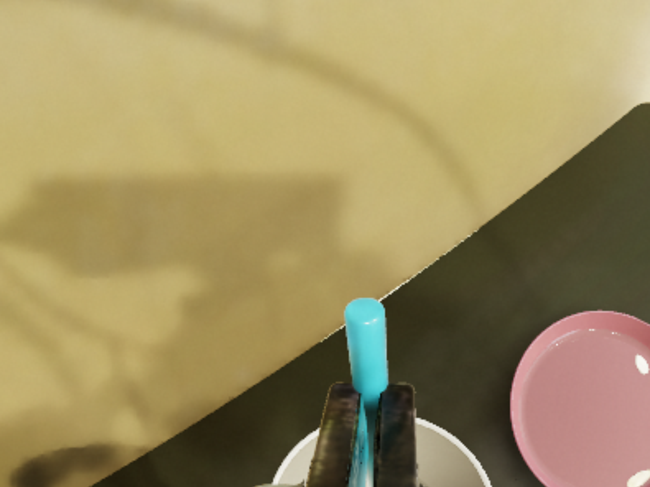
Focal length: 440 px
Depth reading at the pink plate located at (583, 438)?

0.301 m.

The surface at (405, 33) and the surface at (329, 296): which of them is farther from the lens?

The surface at (329, 296).

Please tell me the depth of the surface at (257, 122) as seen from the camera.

0.213 m.

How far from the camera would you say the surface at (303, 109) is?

0.224 m.

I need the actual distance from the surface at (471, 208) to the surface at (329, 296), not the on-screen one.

0.169 m.

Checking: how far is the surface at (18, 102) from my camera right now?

0.138 m.

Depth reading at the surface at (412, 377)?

0.369 m.

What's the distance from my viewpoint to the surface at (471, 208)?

0.418 m.

